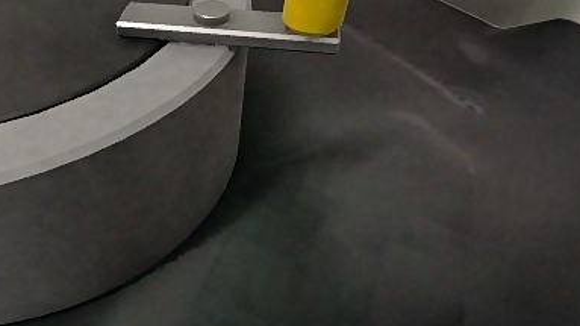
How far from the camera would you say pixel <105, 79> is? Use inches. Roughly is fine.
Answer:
about 5 inches
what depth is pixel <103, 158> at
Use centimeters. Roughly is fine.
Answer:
about 10 centimeters
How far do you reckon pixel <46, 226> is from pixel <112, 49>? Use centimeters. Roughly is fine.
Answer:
about 6 centimeters
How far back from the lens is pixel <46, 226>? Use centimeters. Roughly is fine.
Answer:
about 10 centimeters
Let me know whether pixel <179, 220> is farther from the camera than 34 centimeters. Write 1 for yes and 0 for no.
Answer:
0
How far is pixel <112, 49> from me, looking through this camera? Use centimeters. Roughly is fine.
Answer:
about 13 centimeters
